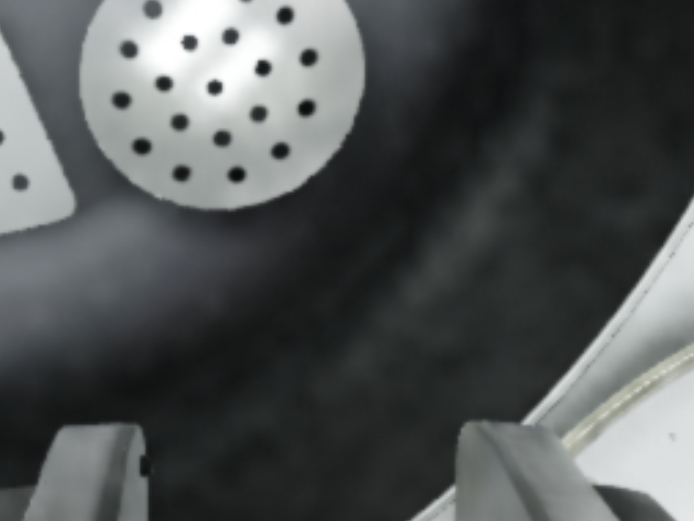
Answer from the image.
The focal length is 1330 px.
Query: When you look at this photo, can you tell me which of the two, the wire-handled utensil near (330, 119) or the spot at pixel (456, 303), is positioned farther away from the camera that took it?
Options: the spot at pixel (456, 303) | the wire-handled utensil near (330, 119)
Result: the wire-handled utensil near (330, 119)
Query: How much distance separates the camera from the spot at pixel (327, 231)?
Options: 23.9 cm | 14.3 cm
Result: 23.9 cm
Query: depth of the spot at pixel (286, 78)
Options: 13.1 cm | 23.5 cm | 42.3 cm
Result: 23.5 cm
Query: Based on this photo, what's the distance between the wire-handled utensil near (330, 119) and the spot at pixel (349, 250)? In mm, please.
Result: 23 mm
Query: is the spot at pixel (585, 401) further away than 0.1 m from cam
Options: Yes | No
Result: Yes
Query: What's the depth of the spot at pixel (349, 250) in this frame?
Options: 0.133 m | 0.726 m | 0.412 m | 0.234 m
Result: 0.234 m
